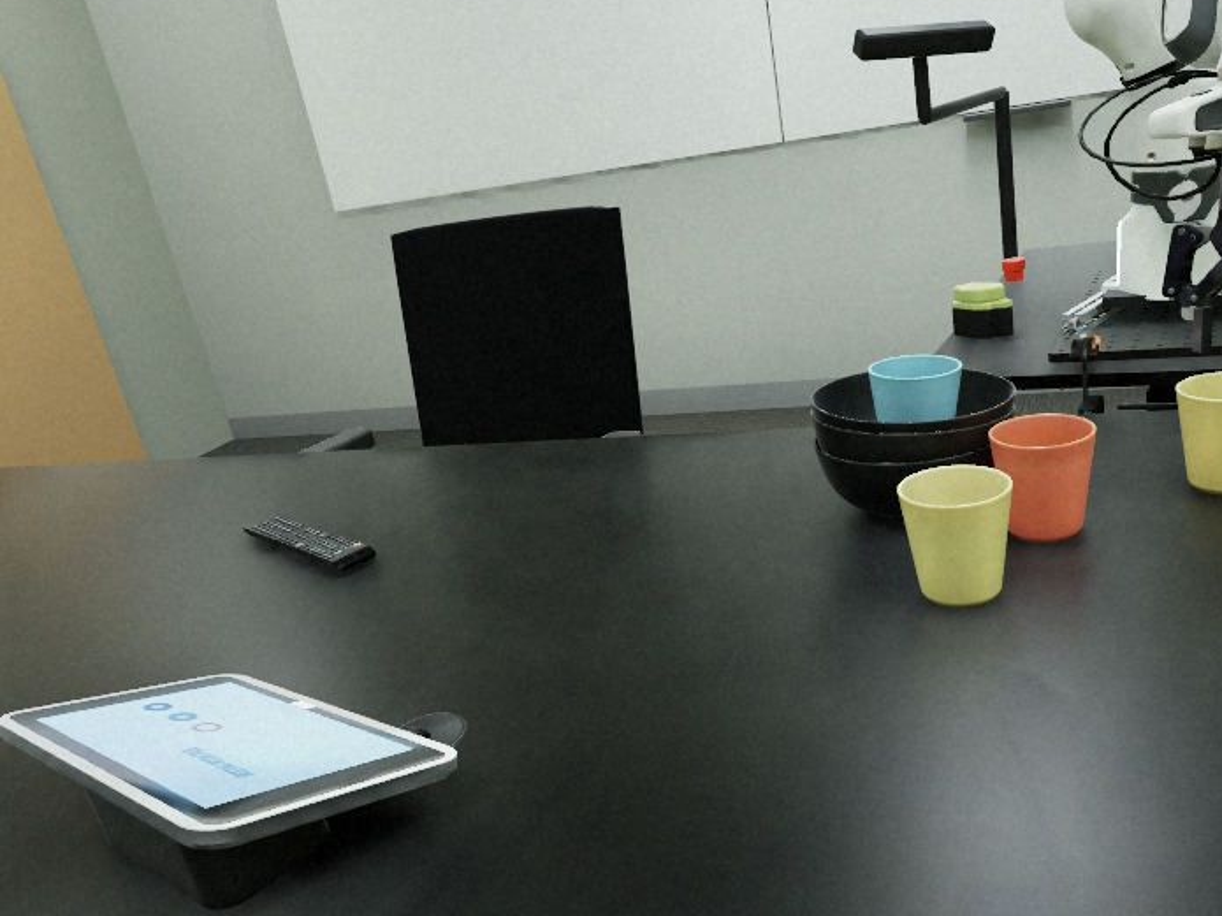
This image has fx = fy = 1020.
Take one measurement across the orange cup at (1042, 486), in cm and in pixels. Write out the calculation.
True size ≈ 10.5 cm
Endpoints: (1042, 413), (1042, 541)
Size in pixels = 541 - 413 = 128 px
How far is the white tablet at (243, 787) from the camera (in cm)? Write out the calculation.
True size ≈ 21.5 cm
Endpoints: (97, 814), (454, 748)
Size in pixels = sqrt((454 - 97)^2 + (814 - 748)^2) = 363 px
Distance from the camera = focal length * true size / size in pixels = 1020 * 21.5 / 363 = 60.4 cm
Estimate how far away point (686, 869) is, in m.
0.520
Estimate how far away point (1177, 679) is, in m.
0.600
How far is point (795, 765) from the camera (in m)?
0.584
